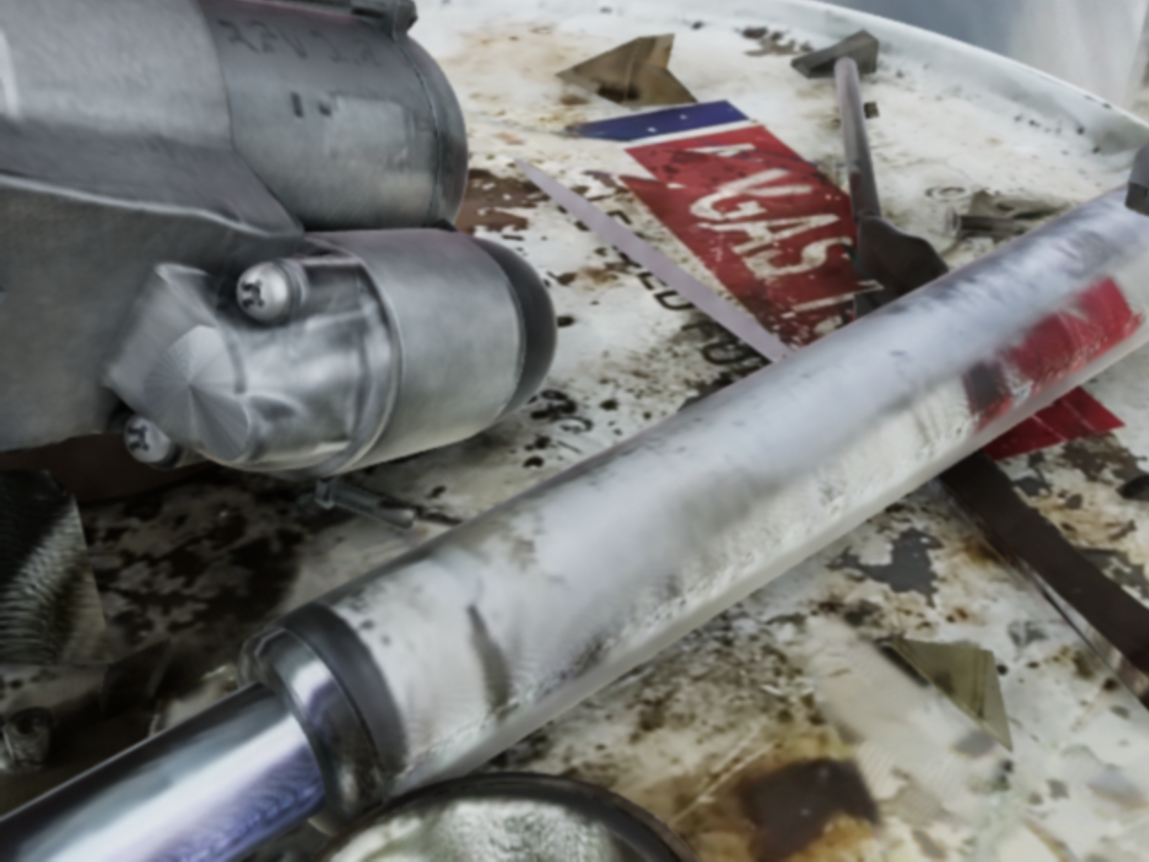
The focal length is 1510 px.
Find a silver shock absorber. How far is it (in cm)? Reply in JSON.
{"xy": [461, 685], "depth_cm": 25.4}
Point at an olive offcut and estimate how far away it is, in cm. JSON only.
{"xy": [939, 664], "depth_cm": 30.2}
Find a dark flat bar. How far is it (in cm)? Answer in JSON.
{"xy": [1110, 622], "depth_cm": 31.0}
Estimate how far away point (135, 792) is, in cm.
23.1
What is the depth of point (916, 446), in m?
0.33
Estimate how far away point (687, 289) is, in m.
0.43
